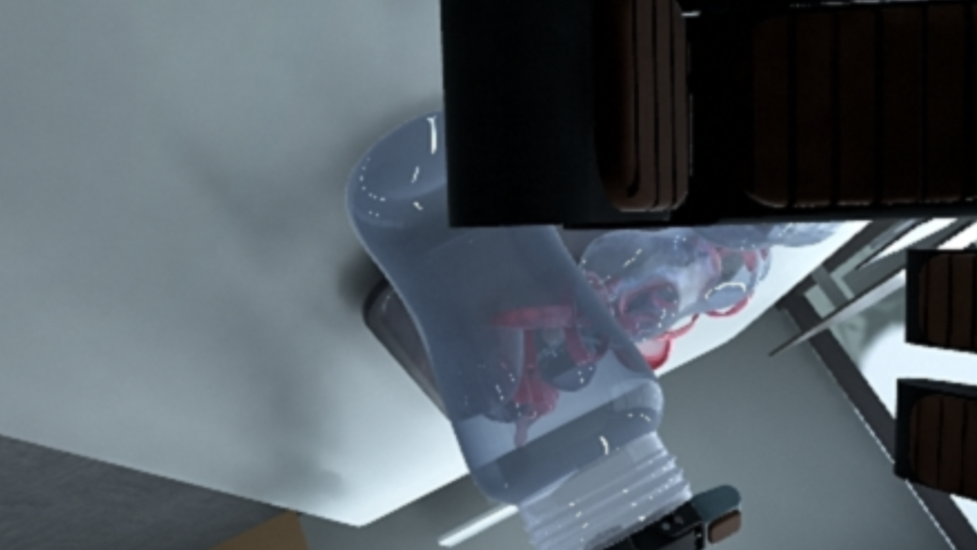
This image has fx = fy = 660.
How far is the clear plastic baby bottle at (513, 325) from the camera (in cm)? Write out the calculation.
True size ≈ 13.9 cm
Endpoints: (411, 120), (620, 539)
Apparent size = √((620 − 411)² + (539 − 120)²) = 468 px
Depth = focal length × true size / apparent size = 660 × 13.9 / 468 = 19.6 cm
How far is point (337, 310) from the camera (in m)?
0.331
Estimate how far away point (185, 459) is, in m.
0.421
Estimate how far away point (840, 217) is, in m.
0.064
